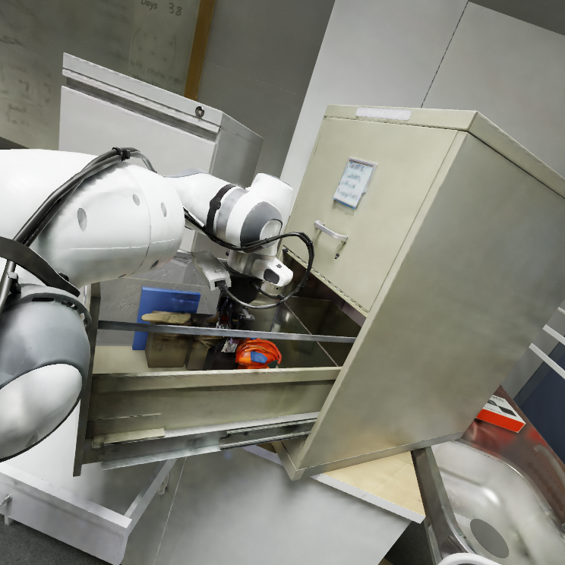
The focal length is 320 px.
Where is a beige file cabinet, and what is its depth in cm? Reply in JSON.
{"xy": [441, 323], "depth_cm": 68.5}
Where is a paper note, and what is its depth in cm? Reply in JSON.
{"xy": [343, 193], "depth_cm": 65.4}
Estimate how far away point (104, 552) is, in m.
0.626
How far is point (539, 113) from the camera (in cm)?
102.5
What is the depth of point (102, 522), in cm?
59.3
